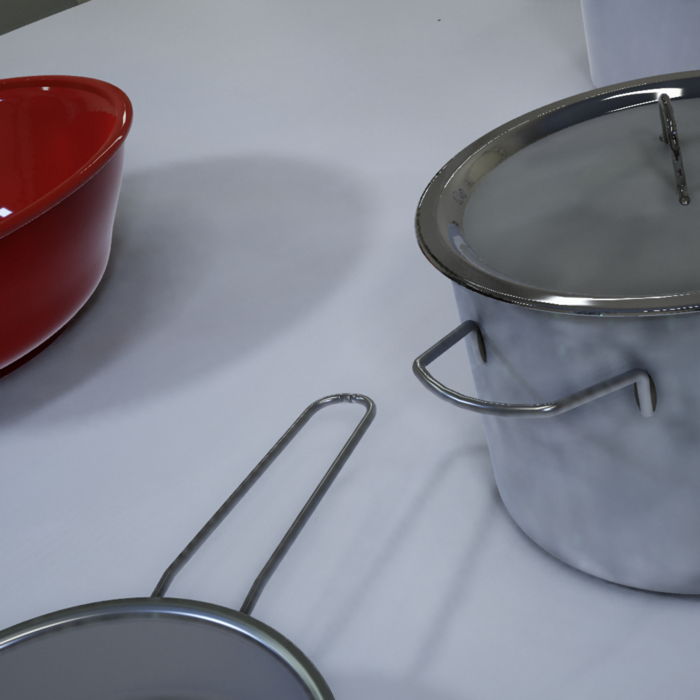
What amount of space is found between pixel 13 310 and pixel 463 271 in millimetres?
171

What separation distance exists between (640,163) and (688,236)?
0.102 ft

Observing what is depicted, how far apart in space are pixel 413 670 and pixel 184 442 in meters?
0.11

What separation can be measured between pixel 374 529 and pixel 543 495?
4.9 centimetres

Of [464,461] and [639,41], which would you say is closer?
[464,461]

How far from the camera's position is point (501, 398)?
0.24 meters

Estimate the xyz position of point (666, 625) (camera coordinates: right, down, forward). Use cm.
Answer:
(5.9, 5.1, 23.2)

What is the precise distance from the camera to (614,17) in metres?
0.43

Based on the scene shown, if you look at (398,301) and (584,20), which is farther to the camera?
(584,20)

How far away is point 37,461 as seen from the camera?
0.33m

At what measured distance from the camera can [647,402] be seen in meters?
0.21

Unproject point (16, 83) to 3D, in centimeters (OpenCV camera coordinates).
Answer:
(-11.7, -9.3, 43.9)

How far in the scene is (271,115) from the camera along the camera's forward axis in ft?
1.70

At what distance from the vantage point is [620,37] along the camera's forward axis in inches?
16.86

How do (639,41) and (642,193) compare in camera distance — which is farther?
(639,41)

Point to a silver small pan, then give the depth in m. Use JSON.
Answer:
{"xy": [98, 664], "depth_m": 0.236}

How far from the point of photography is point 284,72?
0.56 meters

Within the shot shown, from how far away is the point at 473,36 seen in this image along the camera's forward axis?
1.777ft
